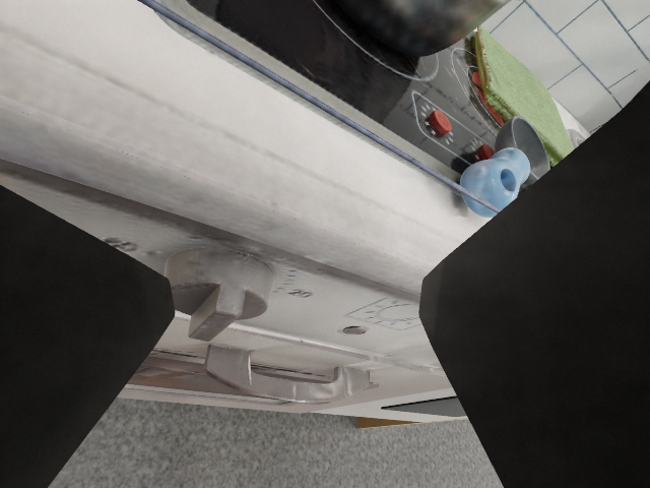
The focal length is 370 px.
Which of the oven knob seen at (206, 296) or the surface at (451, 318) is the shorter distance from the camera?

The surface at (451, 318).

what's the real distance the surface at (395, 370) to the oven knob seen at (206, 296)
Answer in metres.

About 0.194 m.

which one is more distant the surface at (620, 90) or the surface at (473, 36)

The surface at (620, 90).

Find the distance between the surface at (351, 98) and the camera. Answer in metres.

About 0.137 m.

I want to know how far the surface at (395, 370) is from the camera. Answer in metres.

About 0.282 m.

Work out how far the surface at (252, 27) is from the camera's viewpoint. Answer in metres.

About 0.119 m.

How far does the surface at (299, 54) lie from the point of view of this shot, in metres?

About 0.128 m.

